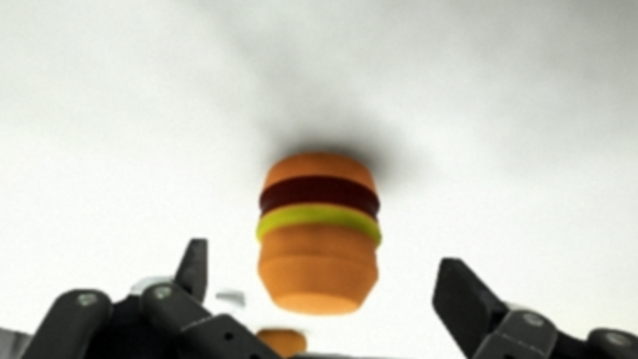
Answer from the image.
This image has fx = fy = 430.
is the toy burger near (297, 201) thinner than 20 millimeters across no
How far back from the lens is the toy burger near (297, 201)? around 169 millimeters
